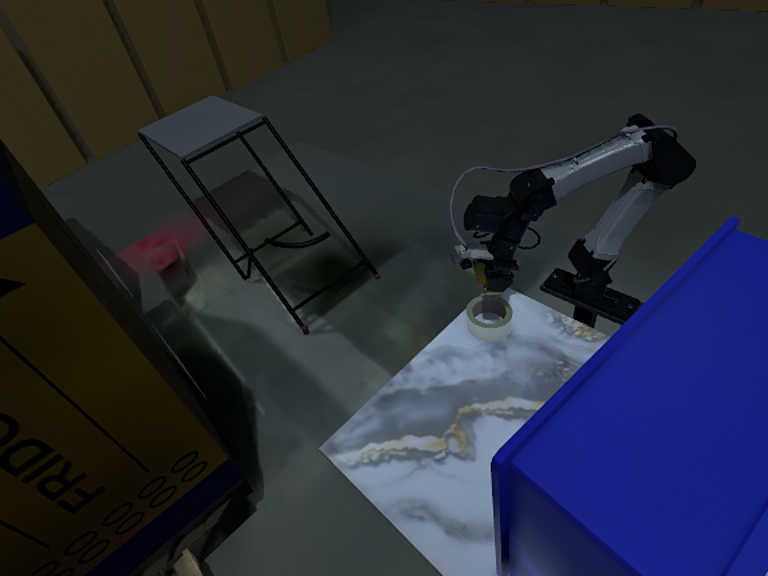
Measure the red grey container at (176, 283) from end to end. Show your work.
True size ~ 39.7 cm
Edge pixels: (159, 246), (199, 311)
Apparent size = sqrt((199 - 159)**2 + (311 - 246)**2) = 76 px
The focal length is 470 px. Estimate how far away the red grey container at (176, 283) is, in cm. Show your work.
Depth = focal length * true size / apparent size = 470 * 39.7 / 76 = 245.5 cm
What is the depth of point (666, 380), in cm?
54.4
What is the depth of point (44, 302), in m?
0.89
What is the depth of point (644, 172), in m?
0.91
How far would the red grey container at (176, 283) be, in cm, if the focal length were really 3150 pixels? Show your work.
Depth = focal length * true size / apparent size = 3150 * 39.7 / 76 = 1645.5 cm
